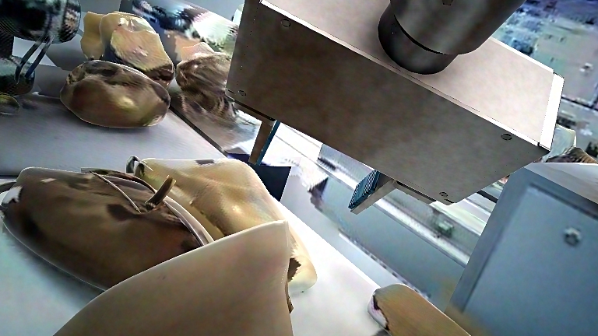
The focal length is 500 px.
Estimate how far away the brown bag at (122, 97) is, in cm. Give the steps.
True size ≈ 30.7 cm
Edges: (64, 83), (168, 109)
Size in the image = sqrt((168 - 64)^2 + (109 - 83)^2) = 107 px
Distance = focal length * true size / size in the image = 500 * 30.7 / 107 = 143.5 cm
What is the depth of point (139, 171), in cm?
111.9
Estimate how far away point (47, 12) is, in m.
1.293
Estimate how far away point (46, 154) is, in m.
1.233
